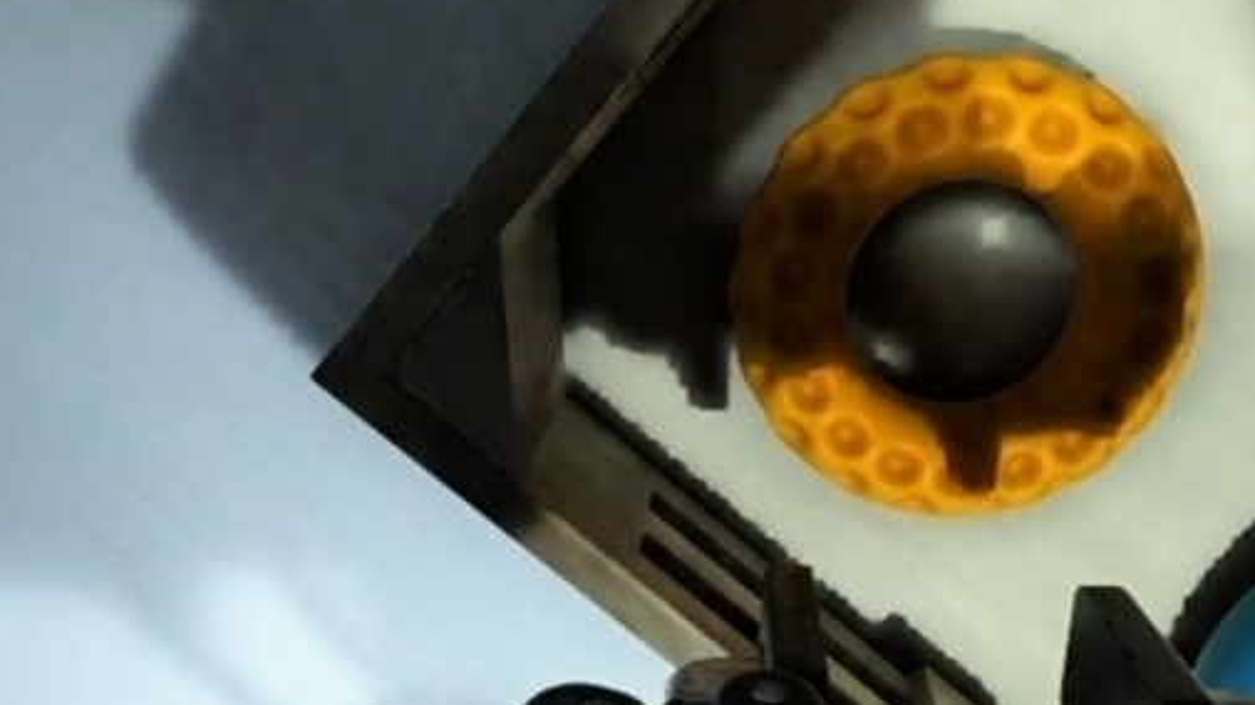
The dimpled ring at (1003, 112) measures 8.6 cm across.
The dimpled ring at (1003, 112) lies at roughly 19.3 cm from the camera.
